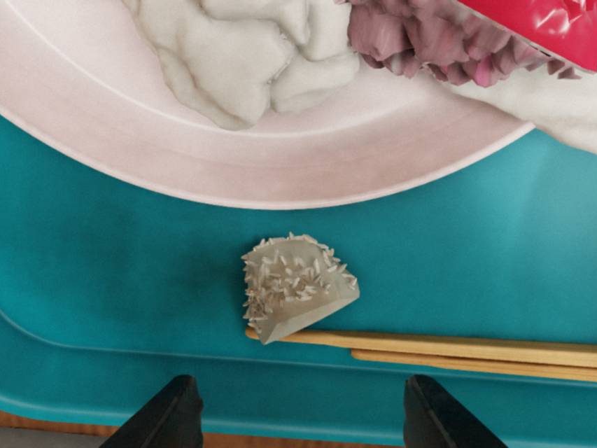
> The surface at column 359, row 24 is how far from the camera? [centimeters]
approx. 8.5 cm
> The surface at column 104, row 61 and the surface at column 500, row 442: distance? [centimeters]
approx. 11.8 cm
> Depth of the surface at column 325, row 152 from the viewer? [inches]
approx. 5.0 in
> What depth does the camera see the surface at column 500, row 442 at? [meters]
approx. 0.069 m
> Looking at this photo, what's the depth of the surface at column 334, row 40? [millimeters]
approx. 86 mm
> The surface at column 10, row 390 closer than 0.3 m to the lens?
yes
